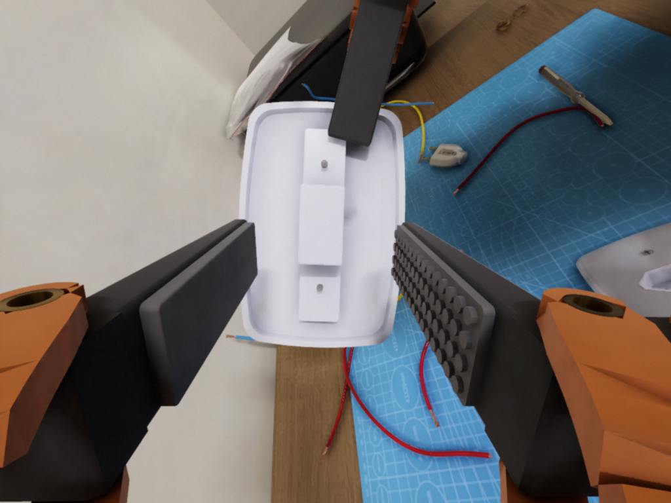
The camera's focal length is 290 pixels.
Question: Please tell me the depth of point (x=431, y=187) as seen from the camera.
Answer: About 40.6 centimetres

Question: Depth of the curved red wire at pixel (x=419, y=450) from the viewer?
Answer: About 26.0 centimetres

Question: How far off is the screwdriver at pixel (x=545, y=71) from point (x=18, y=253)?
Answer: About 60.0 centimetres

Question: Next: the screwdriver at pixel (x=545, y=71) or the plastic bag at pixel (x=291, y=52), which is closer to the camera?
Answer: The screwdriver

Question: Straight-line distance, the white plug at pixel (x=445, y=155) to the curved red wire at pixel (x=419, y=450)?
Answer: About 34.4 centimetres

